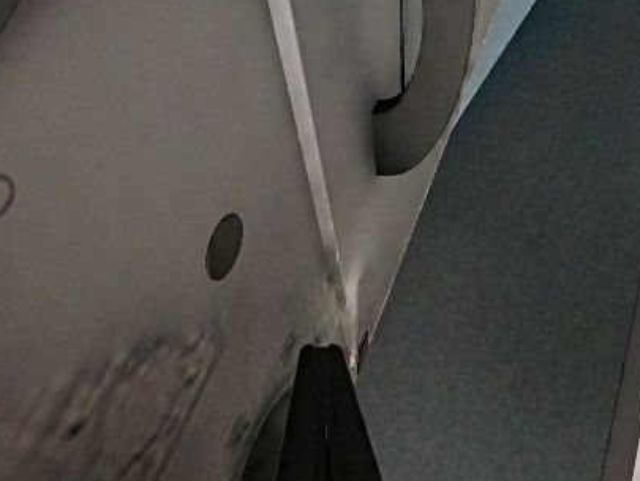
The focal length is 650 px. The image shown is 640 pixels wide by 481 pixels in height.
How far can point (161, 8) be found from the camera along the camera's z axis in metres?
0.080

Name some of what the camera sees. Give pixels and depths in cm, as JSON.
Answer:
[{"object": "toy oven door", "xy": [376, 71], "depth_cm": 16.8}]

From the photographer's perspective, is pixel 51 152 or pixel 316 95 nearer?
pixel 51 152

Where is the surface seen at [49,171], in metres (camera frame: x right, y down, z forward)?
(-0.030, -0.008, 0.069)

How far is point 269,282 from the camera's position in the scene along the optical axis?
14.6 centimetres

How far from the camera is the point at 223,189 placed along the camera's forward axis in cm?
11.0

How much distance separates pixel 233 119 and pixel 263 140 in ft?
0.047

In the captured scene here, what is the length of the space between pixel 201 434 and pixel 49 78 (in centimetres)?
8.8

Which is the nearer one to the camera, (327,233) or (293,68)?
(293,68)

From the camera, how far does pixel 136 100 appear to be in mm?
80

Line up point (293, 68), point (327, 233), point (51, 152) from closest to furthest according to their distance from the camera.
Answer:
point (51, 152) → point (293, 68) → point (327, 233)

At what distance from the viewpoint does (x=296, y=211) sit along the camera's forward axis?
0.149 m

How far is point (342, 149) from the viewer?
0.158 meters

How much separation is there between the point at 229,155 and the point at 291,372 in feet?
0.301

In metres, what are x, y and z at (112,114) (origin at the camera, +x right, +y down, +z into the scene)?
(-0.025, -0.015, 0.077)

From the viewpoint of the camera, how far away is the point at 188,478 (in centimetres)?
13.3

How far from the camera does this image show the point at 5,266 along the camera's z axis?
0.067m

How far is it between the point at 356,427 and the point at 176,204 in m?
0.042
